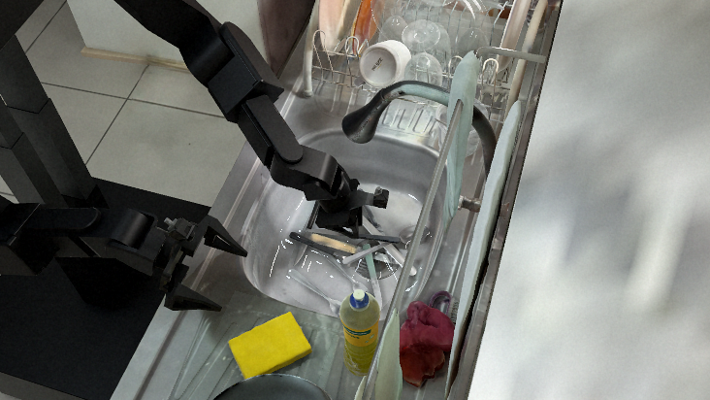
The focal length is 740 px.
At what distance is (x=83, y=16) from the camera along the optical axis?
2698 millimetres

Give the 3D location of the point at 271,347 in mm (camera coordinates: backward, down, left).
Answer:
(-1178, 233, 133)

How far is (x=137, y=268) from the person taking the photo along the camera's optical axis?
115.5 cm

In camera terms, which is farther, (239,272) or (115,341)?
(115,341)

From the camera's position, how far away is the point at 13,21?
1.145 metres

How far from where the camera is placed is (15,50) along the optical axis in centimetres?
135.0

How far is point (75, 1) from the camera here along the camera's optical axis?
8.679 ft

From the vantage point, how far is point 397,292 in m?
0.716

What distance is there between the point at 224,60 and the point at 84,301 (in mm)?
892

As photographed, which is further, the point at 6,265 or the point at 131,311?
the point at 131,311

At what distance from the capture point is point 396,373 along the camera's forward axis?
31.44 inches

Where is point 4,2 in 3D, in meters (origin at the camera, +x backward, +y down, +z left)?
(-1.118, -0.297, 0.527)

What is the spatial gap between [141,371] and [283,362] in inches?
8.96

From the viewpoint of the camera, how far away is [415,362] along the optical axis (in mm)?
1153

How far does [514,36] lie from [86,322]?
1.270m

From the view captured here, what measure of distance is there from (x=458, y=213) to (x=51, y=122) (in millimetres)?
832

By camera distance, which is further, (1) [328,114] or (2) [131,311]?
(2) [131,311]
